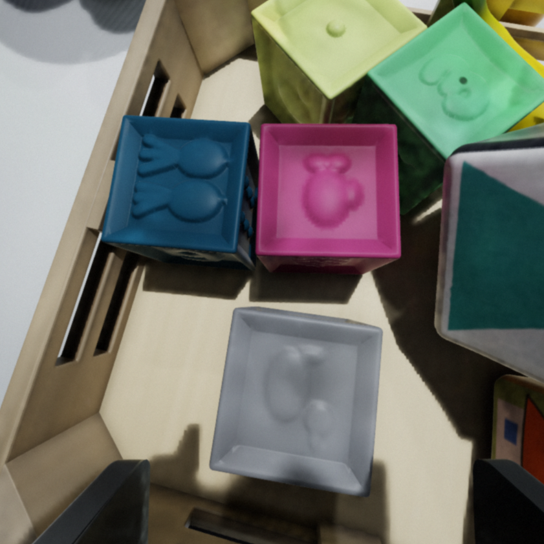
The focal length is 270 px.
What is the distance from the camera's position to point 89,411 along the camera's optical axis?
14.3 cm

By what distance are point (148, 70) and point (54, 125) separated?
104mm

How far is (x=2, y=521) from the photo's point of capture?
0.102 m

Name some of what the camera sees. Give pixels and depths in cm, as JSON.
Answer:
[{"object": "grey box", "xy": [311, 415], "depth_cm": 9.3}, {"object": "magenta block", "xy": [336, 194], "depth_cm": 9.9}, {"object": "lime block", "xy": [305, 85], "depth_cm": 11.9}, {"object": "blue block", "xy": [193, 174], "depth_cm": 10.7}]

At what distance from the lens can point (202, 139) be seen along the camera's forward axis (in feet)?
0.357

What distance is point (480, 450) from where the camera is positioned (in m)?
0.131

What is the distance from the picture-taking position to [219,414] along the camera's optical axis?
9.3 centimetres

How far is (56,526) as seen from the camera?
0.040 m

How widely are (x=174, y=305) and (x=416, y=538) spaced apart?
17.0 cm

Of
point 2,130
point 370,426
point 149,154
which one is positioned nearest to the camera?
point 370,426

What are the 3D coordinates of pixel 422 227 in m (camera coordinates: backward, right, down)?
(-0.147, 0.087, -0.026)

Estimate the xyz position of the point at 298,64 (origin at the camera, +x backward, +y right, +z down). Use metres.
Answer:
(-0.107, 0.011, -0.086)

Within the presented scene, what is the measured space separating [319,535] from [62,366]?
0.139m

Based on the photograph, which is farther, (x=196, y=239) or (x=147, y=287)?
(x=147, y=287)

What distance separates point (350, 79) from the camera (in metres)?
0.104

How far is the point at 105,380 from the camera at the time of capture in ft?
0.490

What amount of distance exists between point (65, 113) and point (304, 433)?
0.235 metres

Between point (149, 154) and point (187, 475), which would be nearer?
point (149, 154)
